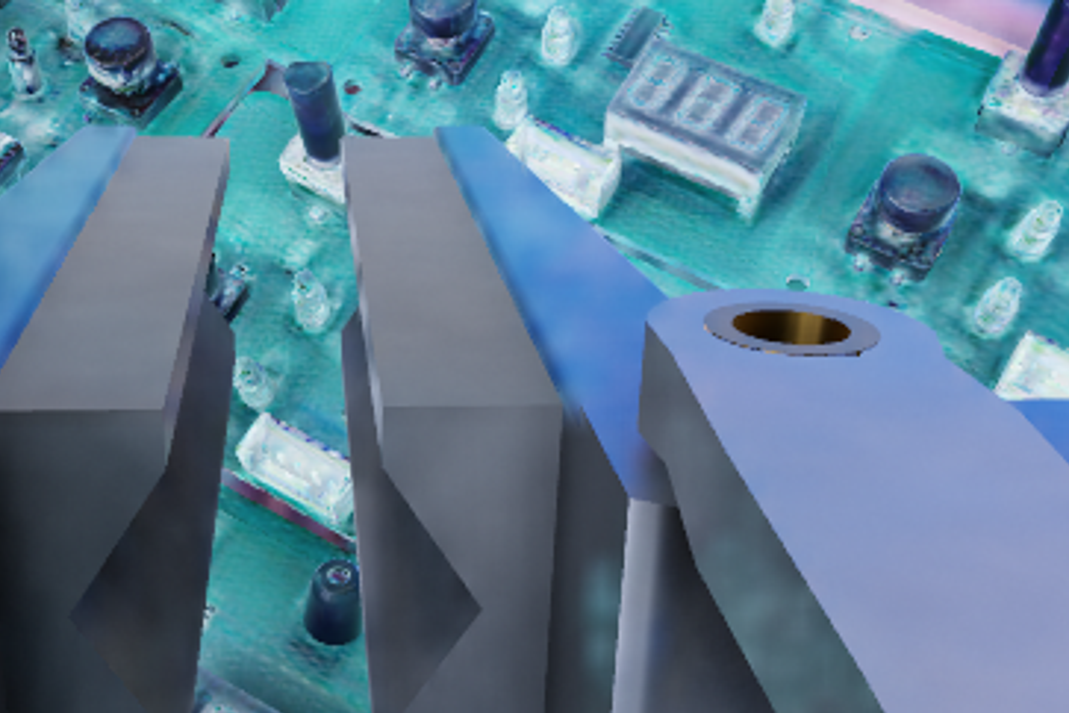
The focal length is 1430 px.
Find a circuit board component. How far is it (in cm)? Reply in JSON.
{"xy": [337, 614], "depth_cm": 16.4}
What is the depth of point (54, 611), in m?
0.062
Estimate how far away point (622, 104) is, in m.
0.190
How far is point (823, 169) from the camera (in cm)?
19.5
